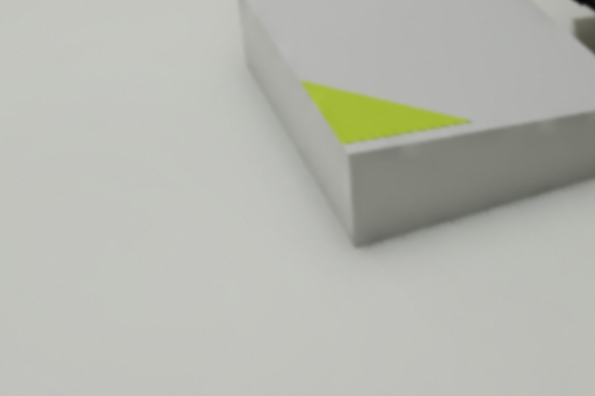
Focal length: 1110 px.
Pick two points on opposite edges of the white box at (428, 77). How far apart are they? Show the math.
Real span ~ 12.2 cm
Opposite edges: (279, 121), (572, 35)
Span in pixels = sqrt((572 - 279)**2 + (121 - 35)**2) = 305 px
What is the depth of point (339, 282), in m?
0.382
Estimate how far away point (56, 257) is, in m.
0.409
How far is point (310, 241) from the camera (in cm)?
40.2
